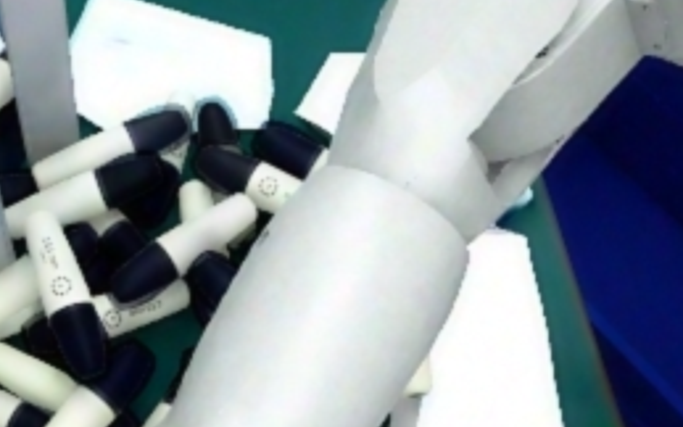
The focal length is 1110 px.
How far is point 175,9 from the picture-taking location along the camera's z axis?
1.076 m

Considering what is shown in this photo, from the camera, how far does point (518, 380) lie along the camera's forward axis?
0.901 m

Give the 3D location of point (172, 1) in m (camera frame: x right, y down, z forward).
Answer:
(-0.163, -0.204, 1.080)

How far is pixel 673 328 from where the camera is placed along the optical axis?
1348mm

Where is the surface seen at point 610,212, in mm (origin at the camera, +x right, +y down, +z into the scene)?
(316, 2, 1416)

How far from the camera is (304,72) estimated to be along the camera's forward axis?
1.059 metres

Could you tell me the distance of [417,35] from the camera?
0.584m

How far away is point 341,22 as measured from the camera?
109.4 cm

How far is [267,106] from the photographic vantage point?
1021mm

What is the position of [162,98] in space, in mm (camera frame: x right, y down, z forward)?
(-162, -104, 1006)

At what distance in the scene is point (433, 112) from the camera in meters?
0.567

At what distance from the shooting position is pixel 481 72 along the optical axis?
57.2 centimetres
